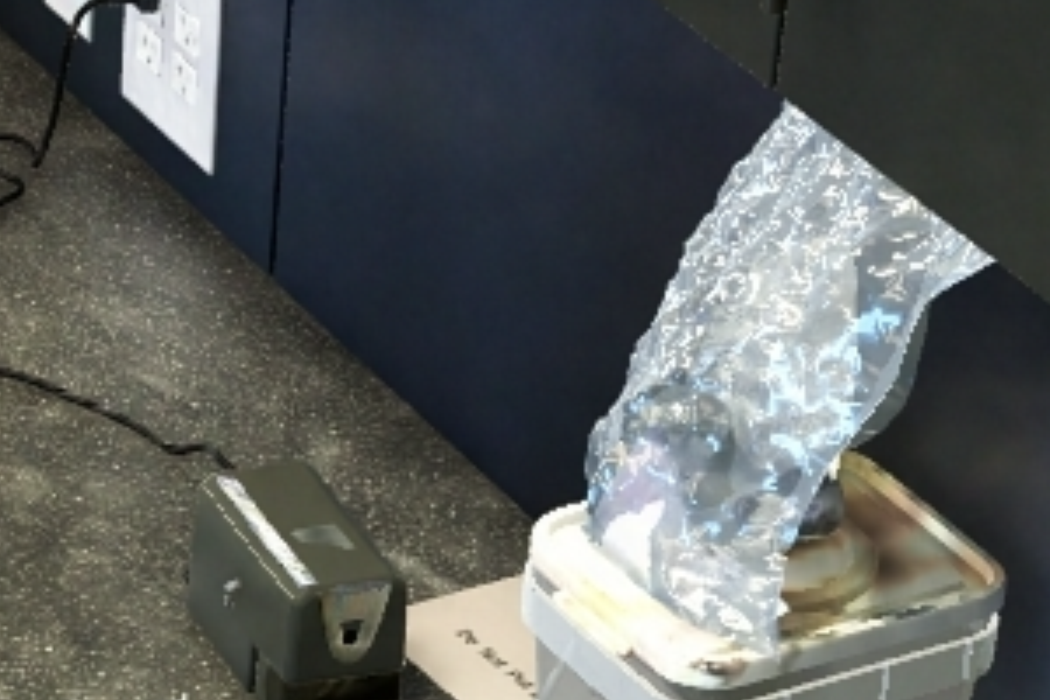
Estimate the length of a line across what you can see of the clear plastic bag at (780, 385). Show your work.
Real size ≈ 13.8 cm
Endpoints: (655, 318), (874, 436)
Size in pixels = √((874 − 655)² + (436 − 318)²) = 249 px
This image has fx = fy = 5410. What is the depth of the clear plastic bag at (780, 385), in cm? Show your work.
Distance from the camera = focal length × real size / size in pixels = 5410 × 13.8 / 249 = 299.8 cm
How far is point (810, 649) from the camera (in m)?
2.935
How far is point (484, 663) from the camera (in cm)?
335.6
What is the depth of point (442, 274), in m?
3.543
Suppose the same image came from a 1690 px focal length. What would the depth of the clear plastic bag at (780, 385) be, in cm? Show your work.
Distance from the camera = focal length × real size / size in pixels = 1690 × 13.8 / 249 = 93.7 cm
